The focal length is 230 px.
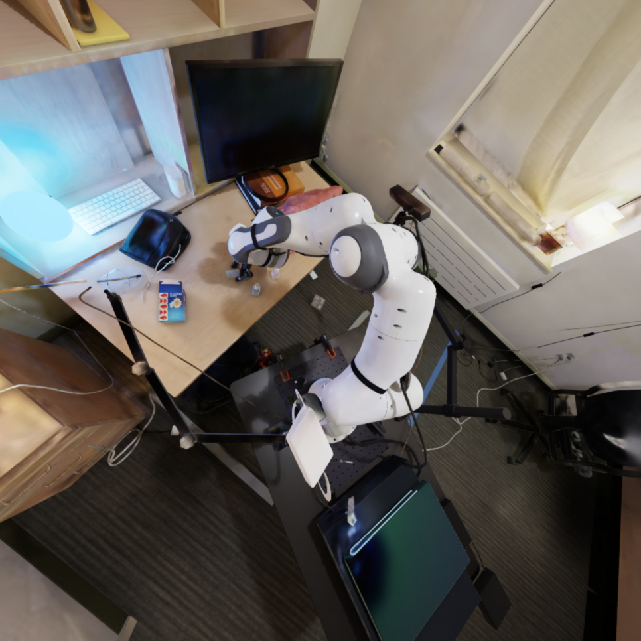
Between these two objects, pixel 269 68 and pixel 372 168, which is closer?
pixel 269 68

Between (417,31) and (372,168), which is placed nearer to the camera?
(417,31)

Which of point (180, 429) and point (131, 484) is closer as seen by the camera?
point (180, 429)

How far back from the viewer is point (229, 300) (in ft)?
2.990

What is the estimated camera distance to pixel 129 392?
1.309 m

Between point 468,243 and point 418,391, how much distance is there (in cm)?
184.7

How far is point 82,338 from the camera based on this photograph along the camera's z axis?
1.316m

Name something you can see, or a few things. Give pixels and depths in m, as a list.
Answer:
- glowing lamp (24,215): 0.652 m
- dark rectangular panel (399,589): 0.650 m
- white keyboard (86,215): 0.817 m
- monitor (288,107): 0.825 m
- rolled towel (517,221): 1.689 m
- pouch (147,236): 0.836 m

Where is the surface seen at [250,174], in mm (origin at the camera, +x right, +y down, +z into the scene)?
(-311, -648, 1042)

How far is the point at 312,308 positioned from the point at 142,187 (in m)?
1.213

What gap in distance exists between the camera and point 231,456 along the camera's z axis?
1373mm

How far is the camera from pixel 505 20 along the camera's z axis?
1172 mm

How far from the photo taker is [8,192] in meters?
0.728

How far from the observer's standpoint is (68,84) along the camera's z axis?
65.2 centimetres

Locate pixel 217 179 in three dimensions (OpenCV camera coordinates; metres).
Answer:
(-0.381, -0.520, 0.863)

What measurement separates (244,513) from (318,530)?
81.5cm

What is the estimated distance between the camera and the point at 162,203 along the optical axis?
3.069 feet

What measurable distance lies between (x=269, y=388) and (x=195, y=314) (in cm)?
38.7
